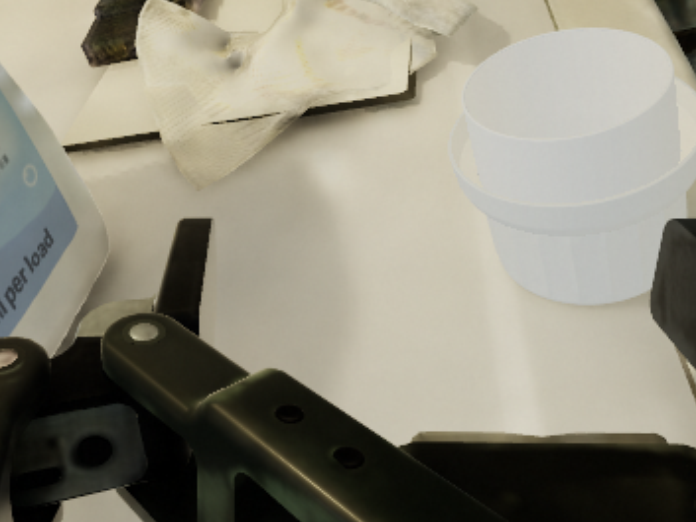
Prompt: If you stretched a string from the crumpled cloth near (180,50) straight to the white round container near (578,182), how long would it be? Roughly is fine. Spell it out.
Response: twenty-five centimetres

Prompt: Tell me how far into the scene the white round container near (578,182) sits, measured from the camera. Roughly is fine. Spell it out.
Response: twenty-three centimetres

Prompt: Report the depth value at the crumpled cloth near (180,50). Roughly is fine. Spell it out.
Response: forty centimetres

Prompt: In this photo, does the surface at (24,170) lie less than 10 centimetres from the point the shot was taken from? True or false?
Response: false

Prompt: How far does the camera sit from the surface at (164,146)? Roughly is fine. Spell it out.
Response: thirty-nine centimetres

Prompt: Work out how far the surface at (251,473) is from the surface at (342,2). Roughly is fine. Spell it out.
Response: thirty-eight centimetres

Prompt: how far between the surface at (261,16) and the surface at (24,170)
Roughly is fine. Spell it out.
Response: twenty-three centimetres

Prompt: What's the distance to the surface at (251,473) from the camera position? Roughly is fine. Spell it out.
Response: nine centimetres

